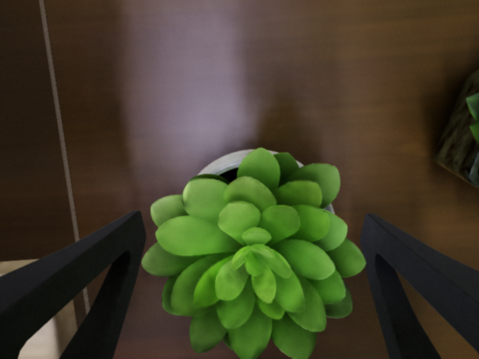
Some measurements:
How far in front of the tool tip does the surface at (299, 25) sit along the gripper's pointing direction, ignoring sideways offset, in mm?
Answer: Something like 62mm.
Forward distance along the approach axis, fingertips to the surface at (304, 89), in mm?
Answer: Still 50mm.
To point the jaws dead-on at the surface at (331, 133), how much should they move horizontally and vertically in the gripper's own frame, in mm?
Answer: 37mm to the right and 20mm up to line up with the surface at (331, 133).
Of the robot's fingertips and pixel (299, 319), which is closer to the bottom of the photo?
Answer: Pixel (299, 319) is nearer the bottom of the photo than the robot's fingertips.
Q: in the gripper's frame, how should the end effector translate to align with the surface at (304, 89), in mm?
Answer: 23mm to the right and 38mm up, roughly.
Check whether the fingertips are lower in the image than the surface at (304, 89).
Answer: Yes.
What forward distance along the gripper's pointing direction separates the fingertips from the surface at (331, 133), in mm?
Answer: Still 42mm.
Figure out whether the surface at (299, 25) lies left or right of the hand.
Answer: Right, as far as I can tell.
